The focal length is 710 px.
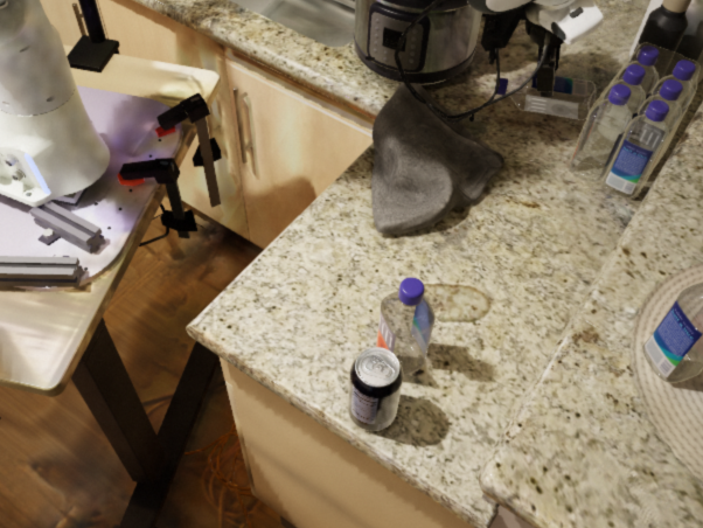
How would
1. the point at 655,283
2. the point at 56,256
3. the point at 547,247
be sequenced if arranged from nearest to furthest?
the point at 655,283
the point at 56,256
the point at 547,247

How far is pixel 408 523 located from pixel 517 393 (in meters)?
0.31

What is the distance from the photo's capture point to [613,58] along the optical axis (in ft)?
4.72

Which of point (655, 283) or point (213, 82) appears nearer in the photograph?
point (655, 283)

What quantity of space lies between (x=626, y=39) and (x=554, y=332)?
0.78m

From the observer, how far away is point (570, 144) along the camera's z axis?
4.207ft

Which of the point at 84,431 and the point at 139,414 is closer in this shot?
the point at 139,414

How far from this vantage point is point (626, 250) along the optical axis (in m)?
0.99

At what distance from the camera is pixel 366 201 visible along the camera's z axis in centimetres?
118.3

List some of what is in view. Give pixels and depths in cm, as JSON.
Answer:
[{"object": "drink can", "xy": [384, 367], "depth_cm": 86.1}, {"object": "grey towel", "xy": [413, 179], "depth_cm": 114.0}, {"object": "water bottle", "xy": [696, 326], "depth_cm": 76.3}]

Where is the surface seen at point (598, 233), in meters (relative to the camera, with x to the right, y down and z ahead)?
(0.405, -0.051, 1.157)

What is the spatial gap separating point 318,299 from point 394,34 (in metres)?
0.52

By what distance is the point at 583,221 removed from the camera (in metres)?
1.17

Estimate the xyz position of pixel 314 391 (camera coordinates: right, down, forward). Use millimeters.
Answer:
(-50, 175, 969)

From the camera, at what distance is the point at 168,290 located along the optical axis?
2.09 m

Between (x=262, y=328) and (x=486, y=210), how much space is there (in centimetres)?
42.7

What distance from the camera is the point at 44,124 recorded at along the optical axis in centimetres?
97.0

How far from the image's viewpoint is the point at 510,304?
106.7 cm
